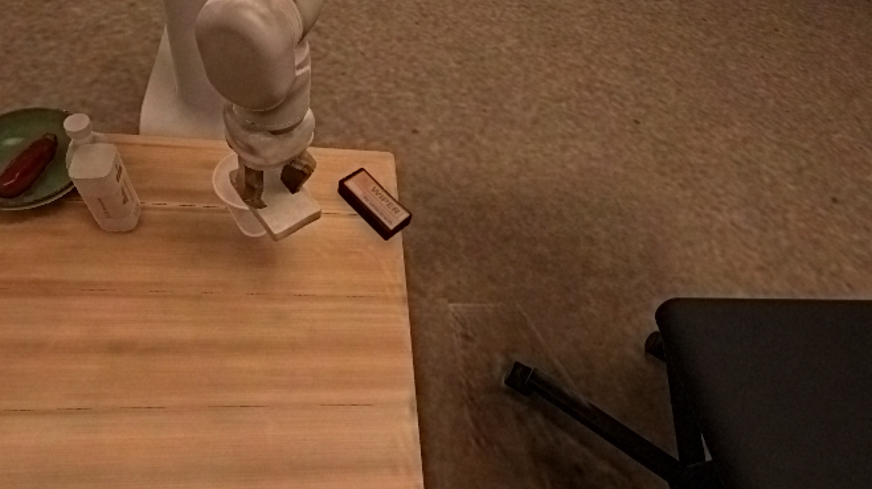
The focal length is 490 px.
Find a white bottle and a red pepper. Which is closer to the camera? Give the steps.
White bottle: at (95, 179), depth ~ 65.4 cm
Red pepper: at (8, 181), depth ~ 74.2 cm
Comparison: 65.4 < 74.2
Answer: white bottle
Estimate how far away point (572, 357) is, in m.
1.225
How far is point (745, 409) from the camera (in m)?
0.687
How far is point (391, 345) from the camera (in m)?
0.716
